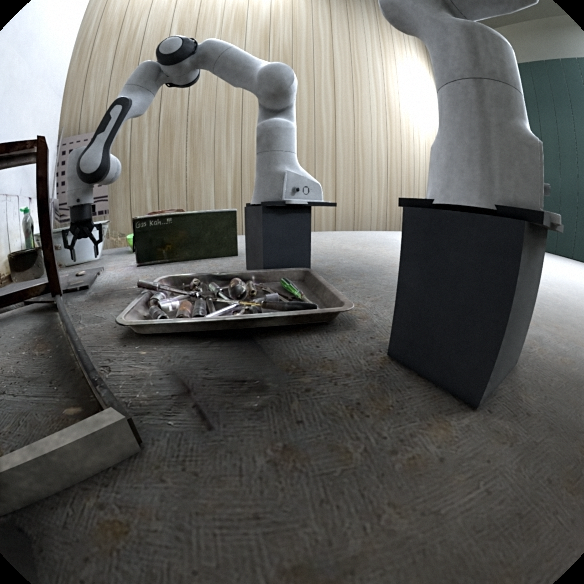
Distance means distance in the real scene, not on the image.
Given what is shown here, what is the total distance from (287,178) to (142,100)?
0.49 meters

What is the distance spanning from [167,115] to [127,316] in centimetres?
165.0

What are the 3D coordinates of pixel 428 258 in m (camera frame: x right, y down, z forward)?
(0.142, -0.035, 0.256)

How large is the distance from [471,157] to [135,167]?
5.948ft

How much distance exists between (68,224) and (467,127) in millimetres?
1996

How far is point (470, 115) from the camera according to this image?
18.3 centimetres

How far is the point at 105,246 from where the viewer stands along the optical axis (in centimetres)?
145.8

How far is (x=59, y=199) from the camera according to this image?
1222 mm

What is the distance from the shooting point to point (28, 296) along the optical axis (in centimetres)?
43.7

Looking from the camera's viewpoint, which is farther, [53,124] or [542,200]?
[53,124]

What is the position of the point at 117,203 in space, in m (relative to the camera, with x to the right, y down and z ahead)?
(-1.125, -0.568, 1.419)

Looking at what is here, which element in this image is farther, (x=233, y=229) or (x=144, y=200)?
(x=144, y=200)

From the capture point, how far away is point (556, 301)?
1.658ft

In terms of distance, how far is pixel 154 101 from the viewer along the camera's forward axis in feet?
4.28

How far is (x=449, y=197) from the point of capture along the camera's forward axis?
22.1 cm

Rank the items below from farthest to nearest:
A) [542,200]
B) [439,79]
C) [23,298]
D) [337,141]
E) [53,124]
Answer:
1. [337,141]
2. [53,124]
3. [23,298]
4. [439,79]
5. [542,200]

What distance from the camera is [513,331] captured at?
20.6cm
